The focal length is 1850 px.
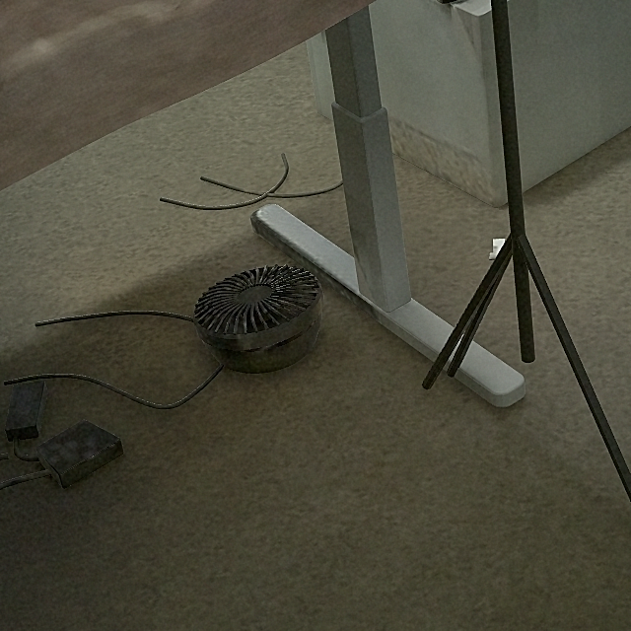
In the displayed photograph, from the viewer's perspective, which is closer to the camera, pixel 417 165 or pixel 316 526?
pixel 316 526

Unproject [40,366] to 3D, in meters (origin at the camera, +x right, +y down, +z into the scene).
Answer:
(-0.440, 0.081, 2.968)

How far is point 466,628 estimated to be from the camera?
2407mm

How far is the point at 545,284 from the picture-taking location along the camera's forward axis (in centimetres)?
245.8

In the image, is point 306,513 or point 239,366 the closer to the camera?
point 306,513

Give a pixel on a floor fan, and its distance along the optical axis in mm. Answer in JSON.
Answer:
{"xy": [250, 314], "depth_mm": 2838}

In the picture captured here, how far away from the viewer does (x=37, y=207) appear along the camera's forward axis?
333.9cm

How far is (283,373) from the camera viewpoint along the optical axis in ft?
9.423

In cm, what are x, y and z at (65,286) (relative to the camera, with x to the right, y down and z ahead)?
(-42.3, -4.9, 313.4)

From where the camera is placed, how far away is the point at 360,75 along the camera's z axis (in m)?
2.648

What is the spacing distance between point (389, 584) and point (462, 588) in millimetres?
99

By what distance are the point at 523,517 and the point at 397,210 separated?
20.84 inches

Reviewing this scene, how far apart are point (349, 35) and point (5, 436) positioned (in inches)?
32.09

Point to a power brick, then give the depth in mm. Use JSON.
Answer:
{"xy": [29, 402], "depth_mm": 2858}

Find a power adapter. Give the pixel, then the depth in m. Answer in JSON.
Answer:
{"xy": [86, 440], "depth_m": 2.761}

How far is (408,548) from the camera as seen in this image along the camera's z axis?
2536mm

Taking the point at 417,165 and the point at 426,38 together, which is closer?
the point at 426,38

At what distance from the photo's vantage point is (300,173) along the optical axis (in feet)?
10.870

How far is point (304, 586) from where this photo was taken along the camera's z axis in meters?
2.506

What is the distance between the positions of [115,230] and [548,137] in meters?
0.768
